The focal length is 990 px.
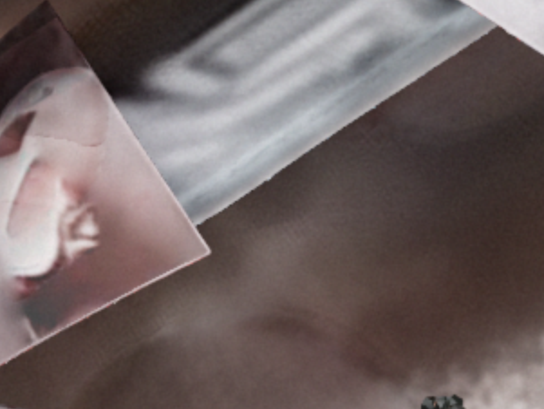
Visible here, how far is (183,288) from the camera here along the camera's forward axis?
0.799 meters

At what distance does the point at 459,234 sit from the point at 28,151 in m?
0.435

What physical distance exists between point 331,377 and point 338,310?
0.163ft

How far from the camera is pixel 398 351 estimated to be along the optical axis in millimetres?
738

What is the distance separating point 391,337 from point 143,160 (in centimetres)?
39.8

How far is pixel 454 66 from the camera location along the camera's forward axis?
31.47 inches

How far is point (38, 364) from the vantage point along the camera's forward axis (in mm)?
812

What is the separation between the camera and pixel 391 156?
2.587 feet

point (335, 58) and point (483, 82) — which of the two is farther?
point (483, 82)

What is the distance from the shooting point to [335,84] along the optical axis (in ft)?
1.275

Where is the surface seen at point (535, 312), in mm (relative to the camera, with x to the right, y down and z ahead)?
(186, 75, 722)

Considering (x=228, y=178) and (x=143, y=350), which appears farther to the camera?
(x=143, y=350)

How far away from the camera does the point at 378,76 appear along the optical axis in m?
0.400

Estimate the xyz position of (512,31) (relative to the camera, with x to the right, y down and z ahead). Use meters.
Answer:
(0.088, -0.064, 0.366)

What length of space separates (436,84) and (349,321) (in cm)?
20.2

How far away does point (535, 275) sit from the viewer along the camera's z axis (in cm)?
73.0

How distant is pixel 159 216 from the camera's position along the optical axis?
377 millimetres

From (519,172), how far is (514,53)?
0.101 metres

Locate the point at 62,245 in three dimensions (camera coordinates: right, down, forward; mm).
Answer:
(-80, 16, 379)

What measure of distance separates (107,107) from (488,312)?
16.34 inches
